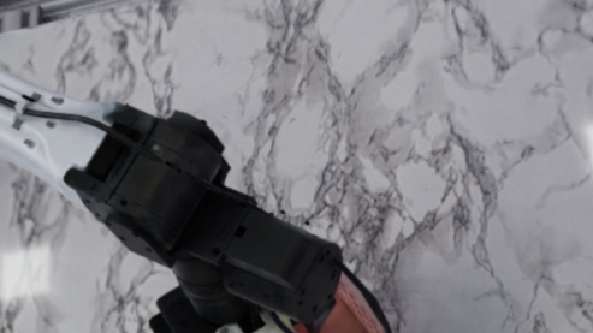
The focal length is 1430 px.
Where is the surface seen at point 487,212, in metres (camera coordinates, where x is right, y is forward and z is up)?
(0.157, 1.174, -0.038)

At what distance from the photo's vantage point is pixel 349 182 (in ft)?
4.029

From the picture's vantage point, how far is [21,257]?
50.95 inches

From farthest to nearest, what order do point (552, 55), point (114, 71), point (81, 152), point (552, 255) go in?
point (114, 71)
point (552, 55)
point (552, 255)
point (81, 152)

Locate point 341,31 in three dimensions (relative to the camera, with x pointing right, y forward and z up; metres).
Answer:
(0.041, 1.309, 0.123)

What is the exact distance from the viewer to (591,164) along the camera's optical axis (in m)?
1.167

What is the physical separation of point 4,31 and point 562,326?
2.196 ft

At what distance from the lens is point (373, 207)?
47.59 inches

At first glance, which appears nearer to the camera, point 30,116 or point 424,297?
point 30,116

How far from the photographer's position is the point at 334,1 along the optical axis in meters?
1.328

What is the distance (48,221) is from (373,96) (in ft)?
1.039

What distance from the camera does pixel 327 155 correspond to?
124.8 centimetres

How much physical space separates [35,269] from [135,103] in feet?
0.596

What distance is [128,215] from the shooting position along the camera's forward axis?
34.91 inches

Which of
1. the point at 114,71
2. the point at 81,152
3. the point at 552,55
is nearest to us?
the point at 81,152

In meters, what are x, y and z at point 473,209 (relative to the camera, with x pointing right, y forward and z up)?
(0.146, 1.179, -0.036)

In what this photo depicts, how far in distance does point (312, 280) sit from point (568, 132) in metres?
0.356

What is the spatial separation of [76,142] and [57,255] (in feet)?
1.291

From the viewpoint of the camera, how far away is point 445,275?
115.8 cm

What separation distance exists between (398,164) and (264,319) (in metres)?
0.259

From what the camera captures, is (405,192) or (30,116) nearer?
(30,116)

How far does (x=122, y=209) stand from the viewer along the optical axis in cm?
88.3

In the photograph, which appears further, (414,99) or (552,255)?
(414,99)
